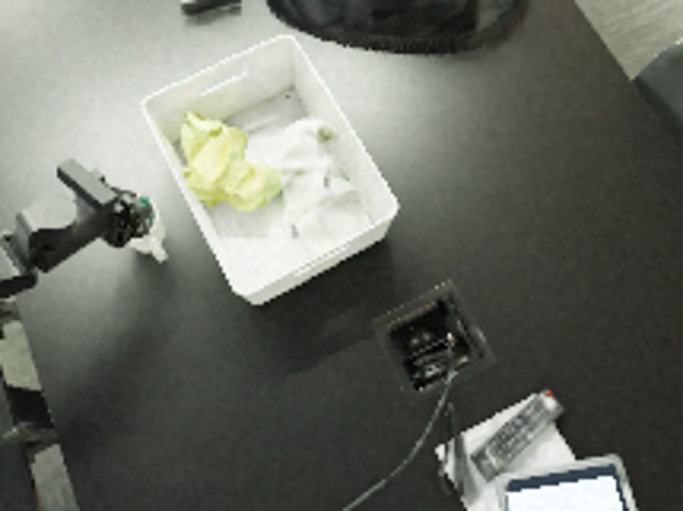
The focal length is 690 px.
I want to know how far the white box near 265,90 is from the camera.
Answer: 1.286 m
Please report the distance between the lens and the light grey cloth near 328,214.
Answer: 1.194 m
How far is it from the light grey cloth near 328,214 over to the white box near 265,90?
Answer: 0.287 m
Could you tell me how far apart the spot at 652,192 and the spot at 347,480 really are?
Answer: 0.758 m
